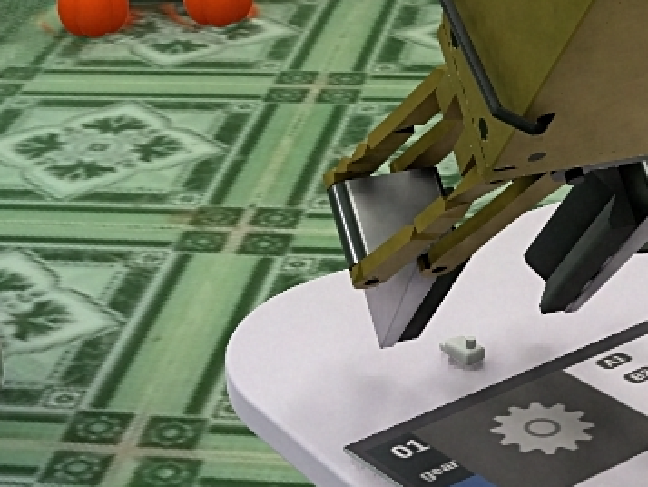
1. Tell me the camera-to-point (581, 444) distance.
Point (581, 444) sits about 50.5 cm away.
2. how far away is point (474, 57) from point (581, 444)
I get 16.0 cm.
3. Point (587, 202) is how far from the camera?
Depth: 50.9 cm.
